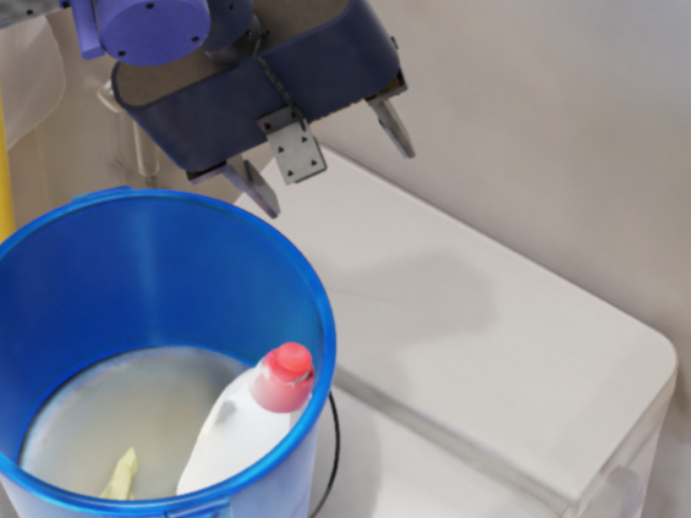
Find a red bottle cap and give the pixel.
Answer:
(294, 357)

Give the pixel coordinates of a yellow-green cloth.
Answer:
(122,477)

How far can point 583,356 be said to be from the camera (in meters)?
1.863

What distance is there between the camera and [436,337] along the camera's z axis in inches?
73.80

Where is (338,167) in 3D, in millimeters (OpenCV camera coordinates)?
(-6, -77, 1979)

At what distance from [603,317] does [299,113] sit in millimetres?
533

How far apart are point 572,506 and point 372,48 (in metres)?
0.527

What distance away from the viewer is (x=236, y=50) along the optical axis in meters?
1.382

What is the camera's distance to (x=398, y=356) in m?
1.864

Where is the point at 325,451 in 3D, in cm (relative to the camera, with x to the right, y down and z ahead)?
(-1.5, 15.0, 181.9)

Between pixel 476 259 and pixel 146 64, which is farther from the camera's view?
pixel 476 259

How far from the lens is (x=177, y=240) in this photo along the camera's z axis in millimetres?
1688

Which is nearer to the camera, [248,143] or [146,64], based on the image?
[146,64]

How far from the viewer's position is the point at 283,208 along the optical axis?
1.953 m

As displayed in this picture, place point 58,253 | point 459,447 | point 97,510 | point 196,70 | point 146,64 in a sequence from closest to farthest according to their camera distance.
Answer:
1. point 146,64
2. point 196,70
3. point 97,510
4. point 58,253
5. point 459,447

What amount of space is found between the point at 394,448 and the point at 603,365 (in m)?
0.183

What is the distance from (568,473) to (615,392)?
84 mm

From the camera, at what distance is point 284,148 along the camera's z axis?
1.440 meters

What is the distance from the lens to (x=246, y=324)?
5.680 feet
